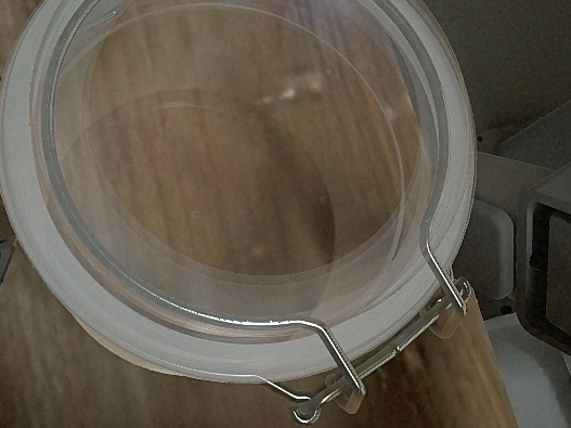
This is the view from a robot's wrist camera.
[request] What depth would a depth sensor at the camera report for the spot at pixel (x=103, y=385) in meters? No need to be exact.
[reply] 0.18 meters
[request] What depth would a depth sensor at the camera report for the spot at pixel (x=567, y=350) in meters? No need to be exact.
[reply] 0.13 meters
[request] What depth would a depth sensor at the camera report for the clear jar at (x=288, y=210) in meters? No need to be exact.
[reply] 0.10 meters
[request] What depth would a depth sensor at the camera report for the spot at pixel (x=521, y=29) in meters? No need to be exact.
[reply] 0.80 meters
